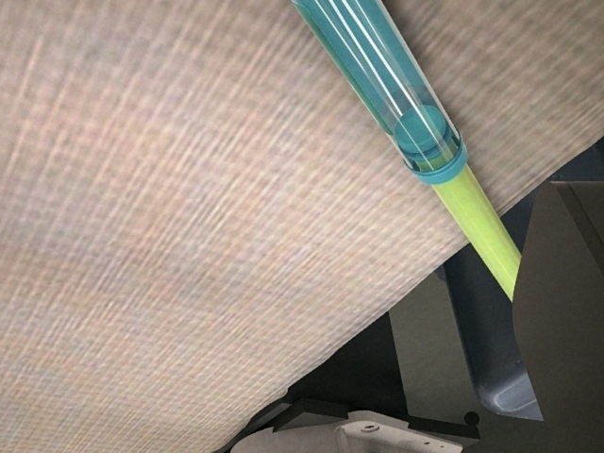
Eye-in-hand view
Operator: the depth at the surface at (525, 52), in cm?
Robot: approximately 32.0 cm
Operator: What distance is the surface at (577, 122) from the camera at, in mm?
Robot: approximately 361 mm
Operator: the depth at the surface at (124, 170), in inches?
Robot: approximately 14.0 in
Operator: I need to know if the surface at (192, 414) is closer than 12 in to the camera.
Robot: nope
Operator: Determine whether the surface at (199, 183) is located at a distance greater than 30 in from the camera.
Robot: nope
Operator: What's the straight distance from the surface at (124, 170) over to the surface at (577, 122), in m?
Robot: approximately 0.221 m
